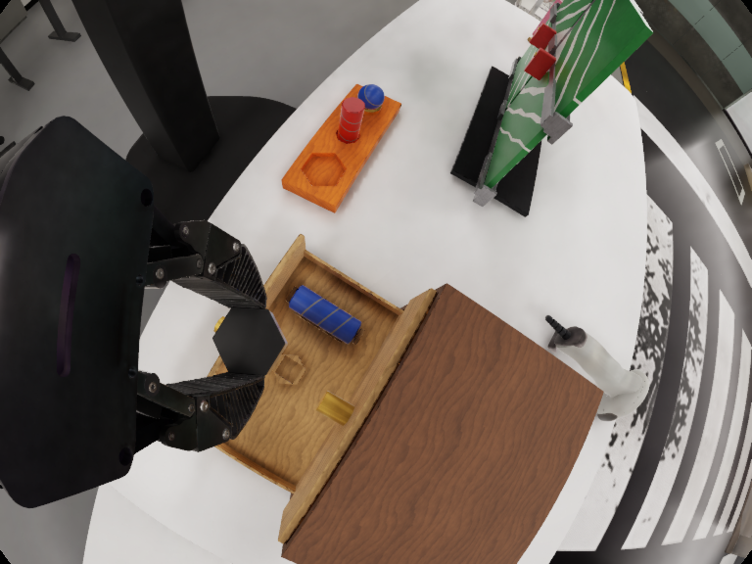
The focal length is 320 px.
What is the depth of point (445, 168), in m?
0.371
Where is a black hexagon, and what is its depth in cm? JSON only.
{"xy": [259, 352], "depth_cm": 17.5}
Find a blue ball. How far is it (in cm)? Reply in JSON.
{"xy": [373, 101], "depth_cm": 32.4}
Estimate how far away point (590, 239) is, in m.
0.399
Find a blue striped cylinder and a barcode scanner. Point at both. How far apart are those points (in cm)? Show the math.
Blue striped cylinder: at (335, 319), depth: about 27.1 cm
Barcode scanner: at (616, 404), depth: about 29.2 cm
Offset across the image: about 35.0 cm
Depth offset = 29.2 - 27.1 = 2.1 cm
Total distance = sqrt(offset across the image^2 + depth offset^2) = sqrt(35.0^2 + 2.1^2) = 35.1 cm
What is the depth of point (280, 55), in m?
1.266
